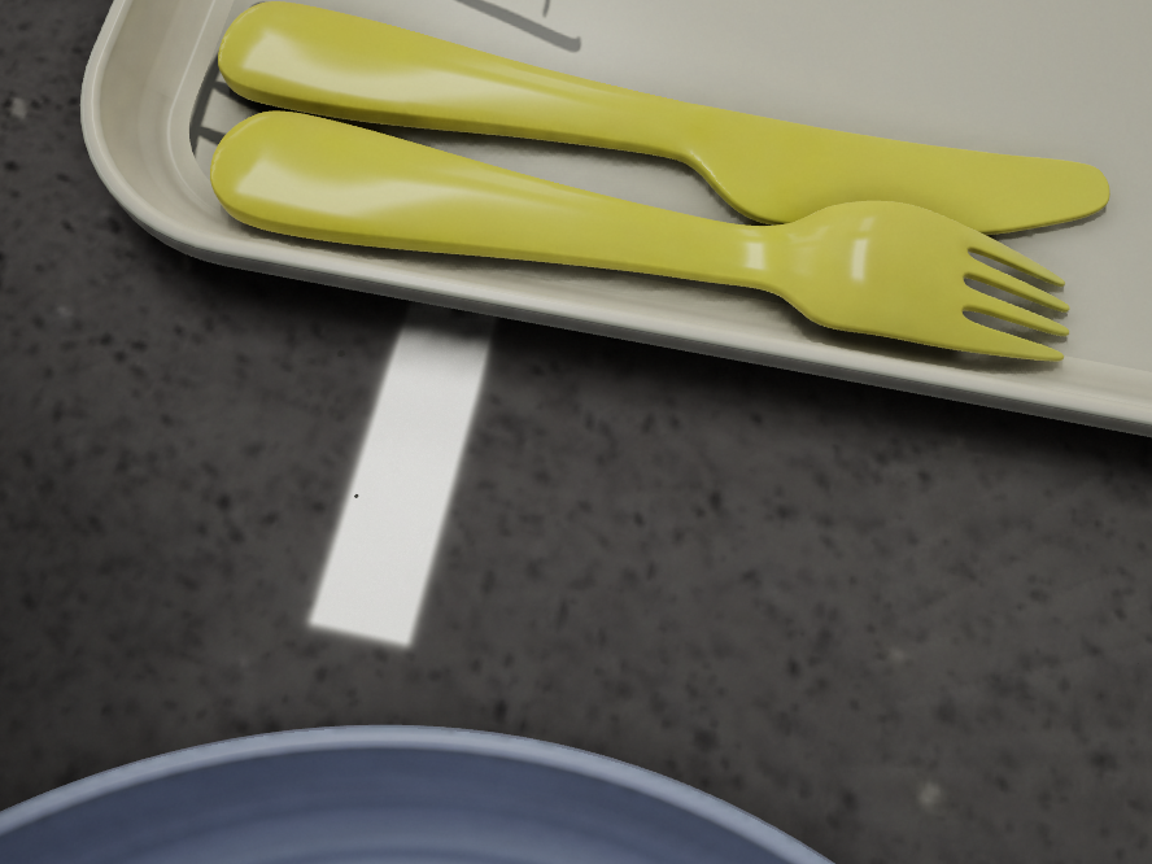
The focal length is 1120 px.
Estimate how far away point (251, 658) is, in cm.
17.9
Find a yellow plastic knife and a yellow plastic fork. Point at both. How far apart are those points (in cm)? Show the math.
Yellow plastic knife: pixel (348, 60), depth ≈ 20.7 cm
Yellow plastic fork: pixel (362, 186), depth ≈ 19.8 cm
Offset in the image plane ≈ 2.5 cm
Depth offset = 20.7 - 19.8 = 0.9 cm
Straight-line distance = sqrt(offset in the image plane^2 + depth offset^2) = sqrt(2.5^2 + 0.9^2) = 2.7 cm
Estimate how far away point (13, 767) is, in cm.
17.1
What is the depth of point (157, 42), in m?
0.21
